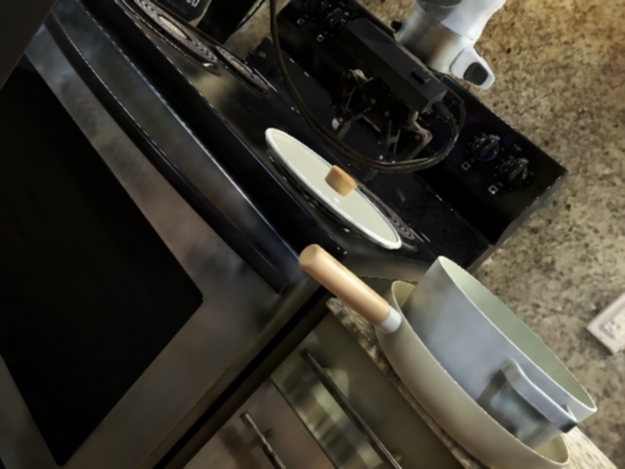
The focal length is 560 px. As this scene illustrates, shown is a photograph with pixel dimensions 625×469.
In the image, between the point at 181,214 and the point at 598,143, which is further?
the point at 598,143

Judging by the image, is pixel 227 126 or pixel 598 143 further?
pixel 598 143

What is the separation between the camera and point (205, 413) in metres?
0.734

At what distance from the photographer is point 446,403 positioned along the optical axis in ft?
1.884

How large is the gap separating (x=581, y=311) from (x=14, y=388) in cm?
100.9

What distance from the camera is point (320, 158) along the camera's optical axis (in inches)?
35.38

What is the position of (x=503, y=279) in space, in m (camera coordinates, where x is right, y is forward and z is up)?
(0.400, 1.177, -0.095)

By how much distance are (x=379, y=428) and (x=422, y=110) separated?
14.55 inches

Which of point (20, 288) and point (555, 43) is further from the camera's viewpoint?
point (555, 43)

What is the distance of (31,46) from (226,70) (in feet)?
1.137

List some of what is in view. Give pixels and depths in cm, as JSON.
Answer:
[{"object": "pan", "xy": [451, 407], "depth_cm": 57.2}, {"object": "range knob", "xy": [336, 18], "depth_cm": 128.6}, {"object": "pot lid", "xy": [333, 196], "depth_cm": 73.7}]

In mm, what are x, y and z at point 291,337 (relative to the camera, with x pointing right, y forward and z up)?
(-26, 708, -130)

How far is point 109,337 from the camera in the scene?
2.475 feet

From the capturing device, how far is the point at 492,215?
1086 mm

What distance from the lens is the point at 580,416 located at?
1.959 feet

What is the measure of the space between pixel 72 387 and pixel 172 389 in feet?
0.578

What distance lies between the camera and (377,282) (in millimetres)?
781

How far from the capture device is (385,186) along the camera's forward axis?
1.204m
